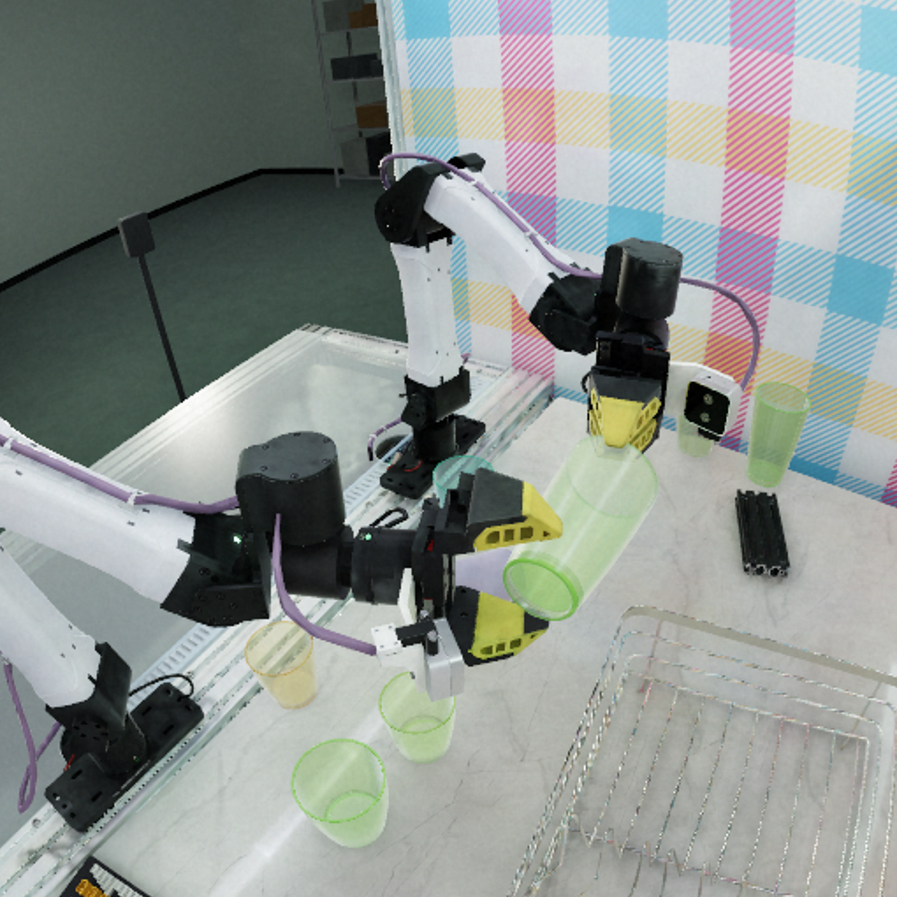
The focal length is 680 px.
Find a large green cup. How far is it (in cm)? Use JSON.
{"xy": [549, 572], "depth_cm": 44.8}
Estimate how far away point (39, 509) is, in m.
0.411
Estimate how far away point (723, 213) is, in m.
0.841
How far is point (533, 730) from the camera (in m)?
0.665
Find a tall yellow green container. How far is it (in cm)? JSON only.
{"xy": [778, 403], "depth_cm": 89.4}
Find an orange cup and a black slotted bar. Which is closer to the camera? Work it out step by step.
Orange cup: pixel (269, 660), depth ~ 72.6 cm
Black slotted bar: pixel (760, 540), depth ~ 80.7 cm
Compare the depths: 72.6 < 80.7
Closer to the camera: orange cup
